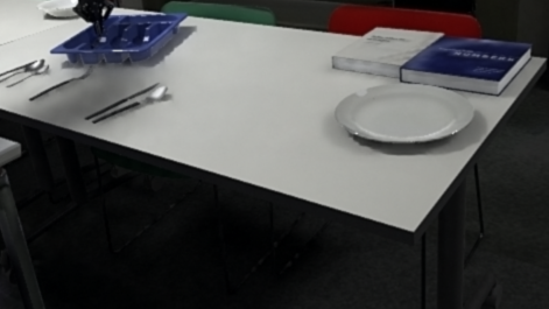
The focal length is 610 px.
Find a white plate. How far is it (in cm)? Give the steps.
Location: (424, 109)
Edge pixels: (334, 113), (474, 113)
Span in pixels = 474 - 334 = 140 px
Real span ≈ 25.8 cm
Depth = focal length × real span / span in pixels = 610 × 25.8 / 140 = 112.4 cm
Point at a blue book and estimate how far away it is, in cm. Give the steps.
Location: (474, 60)
Edge pixels: (410, 60), (520, 70)
Span in pixels = √((520 - 410)² + (70 - 60)²) = 110 px
Real span ≈ 24.0 cm
Depth = focal length × real span / span in pixels = 610 × 24.0 / 110 = 133.1 cm
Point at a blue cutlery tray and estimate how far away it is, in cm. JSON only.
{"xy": [141, 30], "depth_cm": 182.2}
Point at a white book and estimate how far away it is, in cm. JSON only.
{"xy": [386, 50], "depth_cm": 144.3}
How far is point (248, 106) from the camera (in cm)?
129.7
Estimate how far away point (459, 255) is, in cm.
128.8
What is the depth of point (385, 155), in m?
1.055
